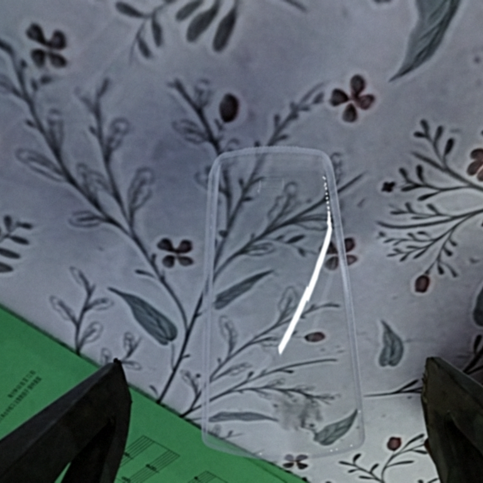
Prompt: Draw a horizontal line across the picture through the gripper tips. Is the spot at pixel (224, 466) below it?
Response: yes

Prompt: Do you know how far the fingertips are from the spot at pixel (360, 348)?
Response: 66 mm

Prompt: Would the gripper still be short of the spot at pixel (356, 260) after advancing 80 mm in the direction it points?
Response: no

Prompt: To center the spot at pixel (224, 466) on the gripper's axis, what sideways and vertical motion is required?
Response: 29 mm left; 118 mm down

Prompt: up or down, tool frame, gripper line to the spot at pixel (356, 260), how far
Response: 13 mm up

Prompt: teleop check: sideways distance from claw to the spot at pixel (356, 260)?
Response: 31 mm right

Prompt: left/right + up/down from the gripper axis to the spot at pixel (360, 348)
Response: 37 mm right; 32 mm down

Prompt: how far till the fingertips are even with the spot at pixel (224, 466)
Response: 45 mm

